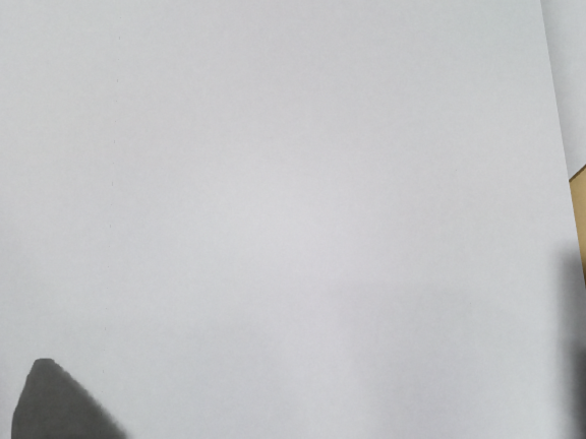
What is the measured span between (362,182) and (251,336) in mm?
34

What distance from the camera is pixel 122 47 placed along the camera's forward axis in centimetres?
11.1

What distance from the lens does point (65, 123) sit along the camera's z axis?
0.108 meters

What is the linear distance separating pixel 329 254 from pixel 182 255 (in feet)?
0.090

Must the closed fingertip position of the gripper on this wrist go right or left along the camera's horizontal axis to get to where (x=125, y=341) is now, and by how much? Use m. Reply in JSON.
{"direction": "left", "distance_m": 0.029}

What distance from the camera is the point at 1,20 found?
0.378 feet

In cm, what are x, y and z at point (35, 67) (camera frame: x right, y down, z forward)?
(-5.5, -3.3, 11.2)

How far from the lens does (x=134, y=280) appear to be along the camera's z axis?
0.099 meters

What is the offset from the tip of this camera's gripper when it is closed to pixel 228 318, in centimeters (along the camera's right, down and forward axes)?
(-1.0, -1.0, 0.8)

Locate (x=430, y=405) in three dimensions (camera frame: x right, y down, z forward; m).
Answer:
(0.023, 0.031, 0.087)

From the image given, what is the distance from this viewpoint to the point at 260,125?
0.335ft

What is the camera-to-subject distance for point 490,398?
85 millimetres

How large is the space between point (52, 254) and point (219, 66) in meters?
0.050

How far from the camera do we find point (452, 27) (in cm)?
10.1

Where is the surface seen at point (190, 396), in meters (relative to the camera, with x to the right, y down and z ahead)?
(-0.018, 0.031, 0.092)

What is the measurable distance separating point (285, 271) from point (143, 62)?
0.053m

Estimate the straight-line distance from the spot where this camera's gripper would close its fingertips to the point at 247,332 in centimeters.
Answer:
1.2

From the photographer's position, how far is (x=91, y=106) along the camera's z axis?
0.108 m

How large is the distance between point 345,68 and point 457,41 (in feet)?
0.070

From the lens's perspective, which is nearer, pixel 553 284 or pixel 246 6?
pixel 553 284

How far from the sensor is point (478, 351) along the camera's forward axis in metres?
0.087

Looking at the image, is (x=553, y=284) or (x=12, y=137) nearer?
(x=553, y=284)
